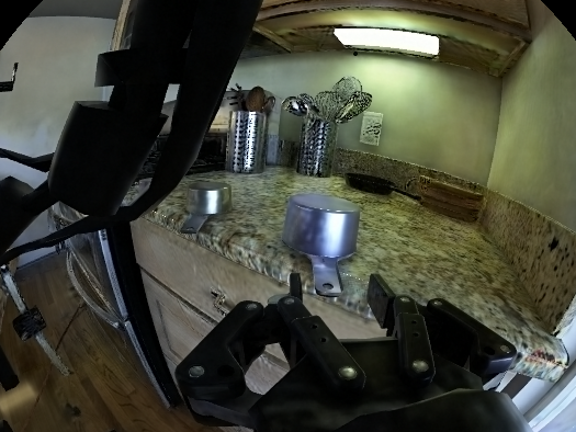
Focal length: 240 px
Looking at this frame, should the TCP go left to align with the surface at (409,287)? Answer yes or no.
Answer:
no
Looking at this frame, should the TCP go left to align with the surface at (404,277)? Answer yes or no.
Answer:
no
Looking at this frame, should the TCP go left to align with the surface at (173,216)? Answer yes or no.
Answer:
yes
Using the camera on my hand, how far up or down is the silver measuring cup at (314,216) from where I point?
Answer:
up by 0.036 m
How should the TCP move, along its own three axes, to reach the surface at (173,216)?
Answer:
left by 0.198 m, up by 0.025 m, forward by 0.165 m
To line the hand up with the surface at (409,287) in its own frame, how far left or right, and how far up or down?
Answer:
right by 0.080 m, down by 0.022 m
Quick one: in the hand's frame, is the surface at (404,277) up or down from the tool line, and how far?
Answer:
down by 0.019 m
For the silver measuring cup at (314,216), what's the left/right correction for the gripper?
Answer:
left by 0.009 m
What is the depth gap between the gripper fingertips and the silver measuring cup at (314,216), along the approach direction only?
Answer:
about 0.072 m
